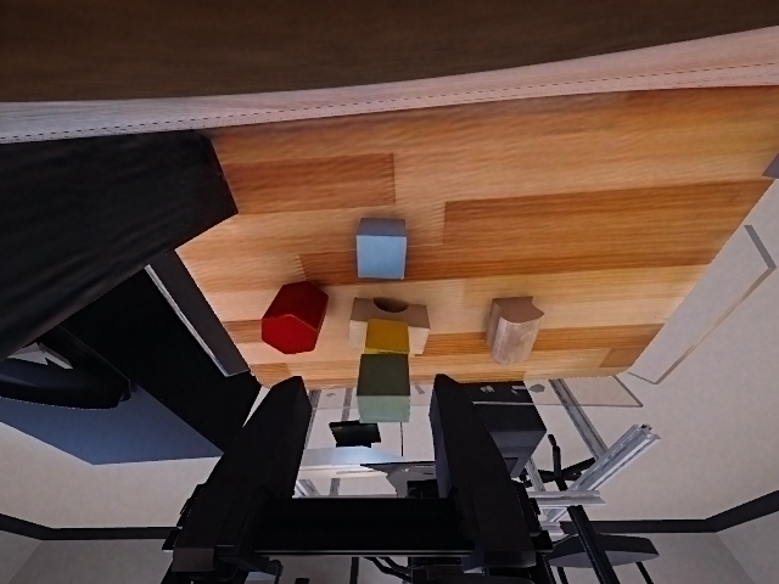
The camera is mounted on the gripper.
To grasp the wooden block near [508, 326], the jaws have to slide right.
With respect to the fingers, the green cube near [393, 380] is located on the right.
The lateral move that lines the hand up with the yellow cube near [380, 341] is two millimetres to the right.
